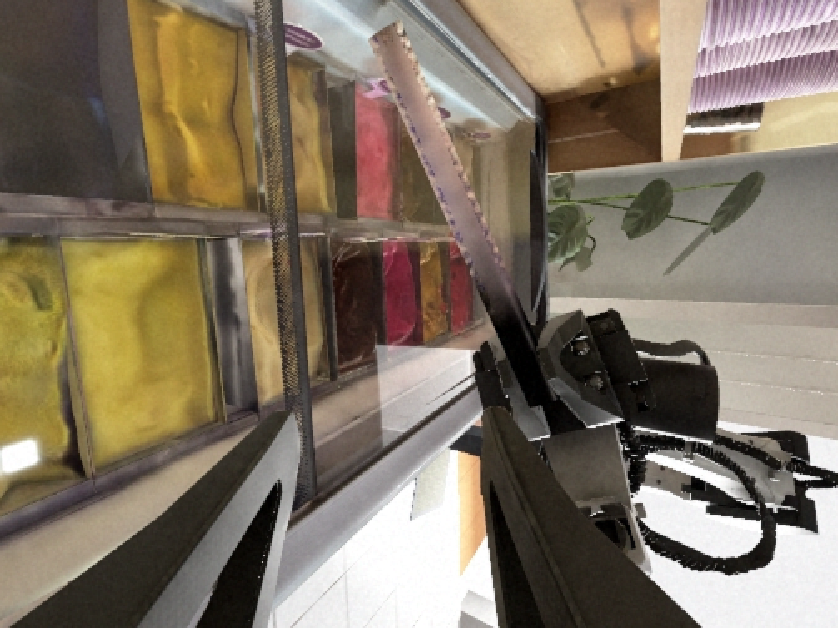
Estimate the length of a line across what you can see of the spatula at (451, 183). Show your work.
Physical size ≈ 19.0 cm
Endpoints: (383, 28), (547, 402)
Size in the image = √((547 - 383)² + (402 - 28)²) = 408 px
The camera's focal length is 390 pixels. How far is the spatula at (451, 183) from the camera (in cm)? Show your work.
Depth = focal length × physical size / size in the image = 390 × 19.0 / 408 = 18.2 cm
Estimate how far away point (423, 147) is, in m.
0.18
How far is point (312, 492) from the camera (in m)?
0.36
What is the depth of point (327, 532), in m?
0.36
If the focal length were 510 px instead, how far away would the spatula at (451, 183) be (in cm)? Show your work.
Depth = focal length × physical size / size in the image = 510 × 19.0 / 408 = 23.8 cm
